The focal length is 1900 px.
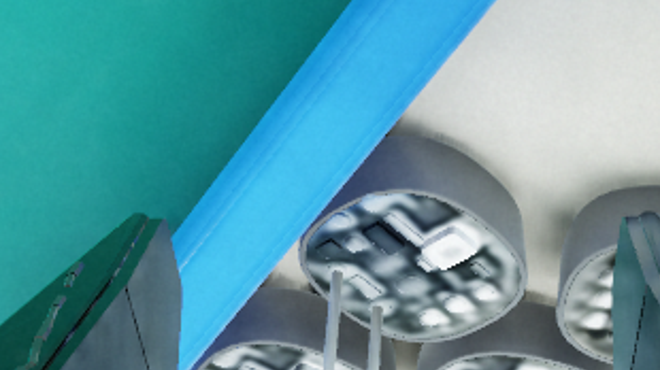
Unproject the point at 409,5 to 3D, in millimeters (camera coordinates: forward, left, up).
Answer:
(183, -8, 17)

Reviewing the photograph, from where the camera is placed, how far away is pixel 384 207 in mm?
223

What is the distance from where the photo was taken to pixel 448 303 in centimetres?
23.4

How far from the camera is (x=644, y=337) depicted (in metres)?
0.131

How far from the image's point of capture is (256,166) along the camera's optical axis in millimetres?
201

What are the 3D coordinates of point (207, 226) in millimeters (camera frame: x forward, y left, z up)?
(209, 13, -5)

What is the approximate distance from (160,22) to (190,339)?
3.7 centimetres

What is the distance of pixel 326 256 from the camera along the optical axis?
0.229 metres

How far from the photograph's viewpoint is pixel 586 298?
232 millimetres

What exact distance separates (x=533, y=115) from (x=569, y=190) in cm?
1.4

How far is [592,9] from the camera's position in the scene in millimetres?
213

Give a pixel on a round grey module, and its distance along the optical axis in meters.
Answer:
(411, 281), 0.231 meters

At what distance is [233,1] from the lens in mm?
221
